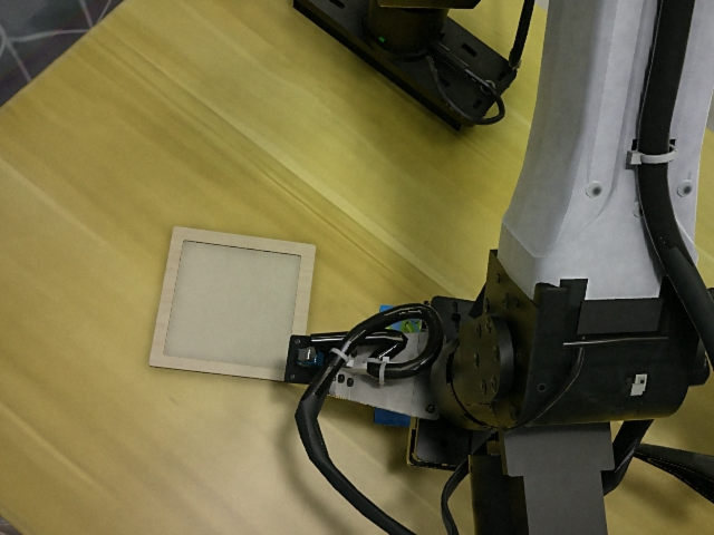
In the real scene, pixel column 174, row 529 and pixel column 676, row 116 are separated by 42 cm, point to point.
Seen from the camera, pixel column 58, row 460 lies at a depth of 53 cm.
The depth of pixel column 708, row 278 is 64 cm.
